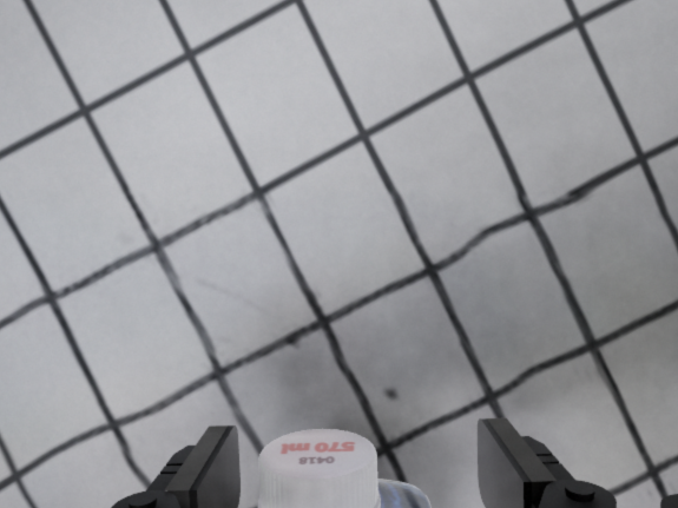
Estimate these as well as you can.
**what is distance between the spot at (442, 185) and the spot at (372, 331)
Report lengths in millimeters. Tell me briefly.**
About 52 millimeters, straight-line.

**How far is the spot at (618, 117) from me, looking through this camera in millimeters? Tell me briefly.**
Roughly 170 millimeters.

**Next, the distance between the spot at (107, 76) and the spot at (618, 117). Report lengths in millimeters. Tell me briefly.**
162 millimeters

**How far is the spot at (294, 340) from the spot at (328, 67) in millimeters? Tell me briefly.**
Roughly 88 millimeters.

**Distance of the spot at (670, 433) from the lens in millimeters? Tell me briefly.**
I'd say 178 millimeters.

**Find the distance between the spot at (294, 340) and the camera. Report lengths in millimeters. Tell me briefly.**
176 millimeters.

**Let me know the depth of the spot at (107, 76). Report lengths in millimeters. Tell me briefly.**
Close to 171 millimeters.

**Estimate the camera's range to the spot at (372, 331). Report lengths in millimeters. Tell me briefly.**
176 millimeters or so.

